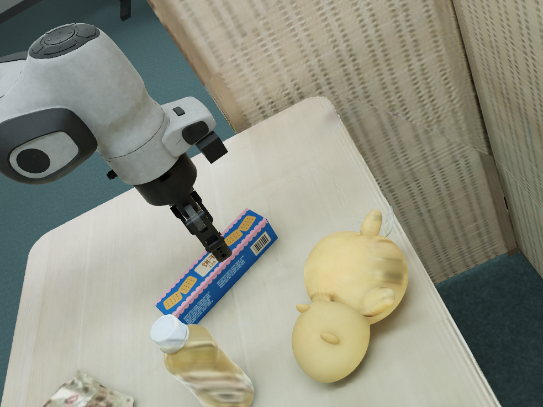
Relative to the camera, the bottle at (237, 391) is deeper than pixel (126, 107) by 4.7in.
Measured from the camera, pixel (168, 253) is 41.0in away.
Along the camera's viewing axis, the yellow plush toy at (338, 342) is 26.4in out.
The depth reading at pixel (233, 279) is 36.0in.
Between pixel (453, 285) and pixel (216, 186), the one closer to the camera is pixel (216, 186).
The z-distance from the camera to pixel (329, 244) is 28.9in.
